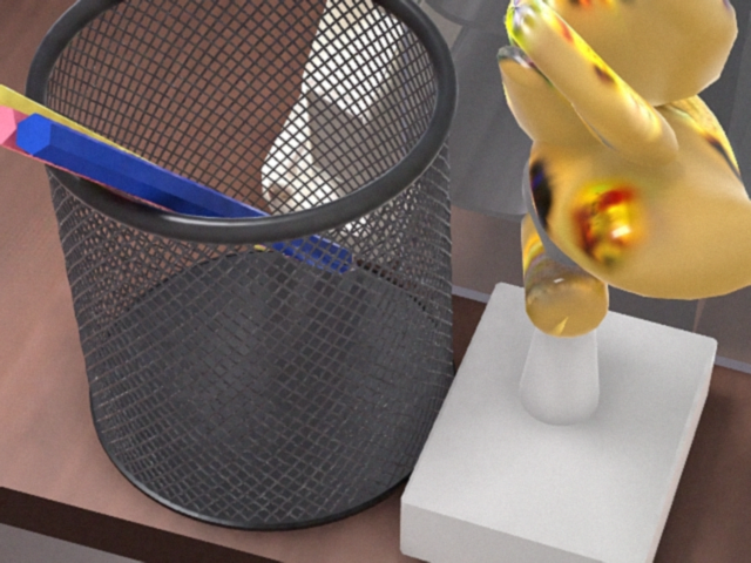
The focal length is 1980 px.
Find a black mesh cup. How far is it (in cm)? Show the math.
Location: (254, 442)
Edges: (65, 266), (451, 266)
Size in the image = 451 - 65 = 386 px
Actual size ~ 8.3 cm
Depth = focal length * actual size / size in the image = 1980 * 8.3 / 386 = 42.6 cm
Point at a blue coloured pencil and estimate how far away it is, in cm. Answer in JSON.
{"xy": [123, 176], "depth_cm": 36.8}
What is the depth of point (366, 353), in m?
0.482
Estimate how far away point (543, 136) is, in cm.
36.3
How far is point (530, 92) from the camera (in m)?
0.345
